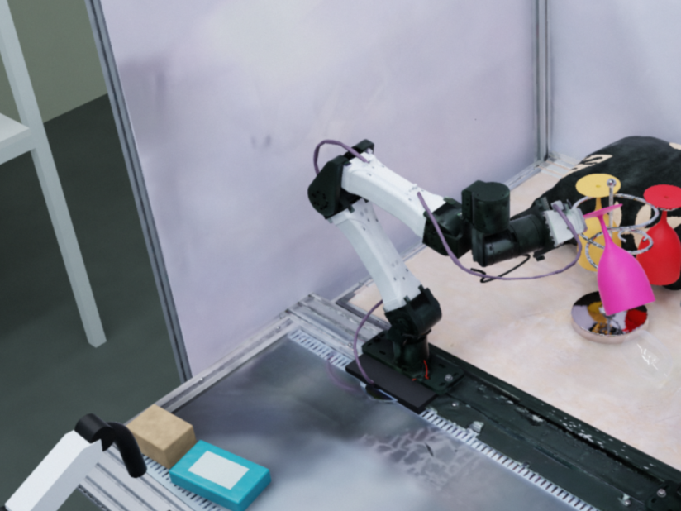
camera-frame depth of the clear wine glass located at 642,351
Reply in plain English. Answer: The clear wine glass located at 642,351 sits 1.94 metres from the camera.
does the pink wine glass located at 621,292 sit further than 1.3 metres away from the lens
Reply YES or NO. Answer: YES.
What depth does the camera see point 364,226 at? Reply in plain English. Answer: In camera coordinates, point 364,226 has a depth of 1.94 metres.
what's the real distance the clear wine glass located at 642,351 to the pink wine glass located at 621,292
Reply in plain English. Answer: Straight-line distance, the clear wine glass located at 642,351 to the pink wine glass located at 621,292: 0.19 metres.
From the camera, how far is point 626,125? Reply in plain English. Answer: Along the camera's viewing axis, point 626,125 is 2.47 metres out.
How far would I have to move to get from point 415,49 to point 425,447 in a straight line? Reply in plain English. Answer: The estimated distance from point 425,447 to point 415,49 is 0.81 metres.
